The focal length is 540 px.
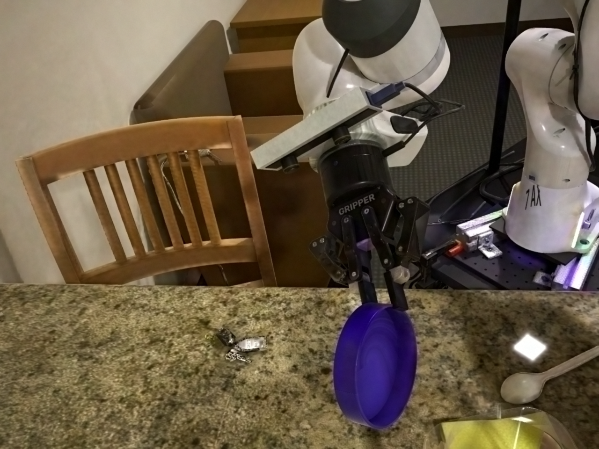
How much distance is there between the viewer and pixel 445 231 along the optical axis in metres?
1.211

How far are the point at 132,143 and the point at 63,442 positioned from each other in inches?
26.17

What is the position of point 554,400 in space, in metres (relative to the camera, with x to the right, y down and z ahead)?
(0.288, 0.199, 0.608)

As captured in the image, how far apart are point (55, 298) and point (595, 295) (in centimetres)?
79.2

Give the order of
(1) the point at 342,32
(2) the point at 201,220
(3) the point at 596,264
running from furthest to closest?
(2) the point at 201,220 > (3) the point at 596,264 > (1) the point at 342,32

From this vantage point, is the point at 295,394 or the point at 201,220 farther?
the point at 201,220

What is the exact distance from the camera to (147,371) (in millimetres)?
712

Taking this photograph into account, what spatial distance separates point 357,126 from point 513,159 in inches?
38.56

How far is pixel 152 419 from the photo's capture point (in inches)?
25.64

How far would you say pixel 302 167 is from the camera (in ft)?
5.330

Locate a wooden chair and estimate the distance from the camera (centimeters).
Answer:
[37,189], 111.7 centimeters

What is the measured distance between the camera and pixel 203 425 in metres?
0.636

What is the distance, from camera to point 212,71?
2.187 m

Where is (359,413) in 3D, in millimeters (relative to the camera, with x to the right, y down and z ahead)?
(52, 164, 467)

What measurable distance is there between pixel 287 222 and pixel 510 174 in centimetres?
72.2

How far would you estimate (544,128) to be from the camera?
927 mm

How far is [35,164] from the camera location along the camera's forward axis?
110.4cm

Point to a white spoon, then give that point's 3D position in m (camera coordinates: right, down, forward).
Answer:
(513,391), at (0.244, 0.190, 0.613)

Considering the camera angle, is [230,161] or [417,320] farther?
[230,161]
